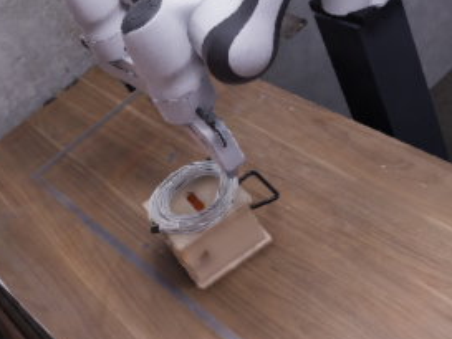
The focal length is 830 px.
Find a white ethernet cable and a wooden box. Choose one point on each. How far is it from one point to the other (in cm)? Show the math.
White ethernet cable: pixel (171, 187), depth ≈ 141.7 cm
Wooden box: pixel (234, 233), depth ≈ 137.5 cm
Offset across the image ≈ 12.8 cm
Depth offset = 141.7 − 137.5 = 4.2 cm
Distance = √(offset across the image² + depth offset²) = √(12.8² + 4.2²) = 13.5 cm
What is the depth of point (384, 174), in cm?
142.9
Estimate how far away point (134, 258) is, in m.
1.51
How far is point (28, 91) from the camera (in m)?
2.04
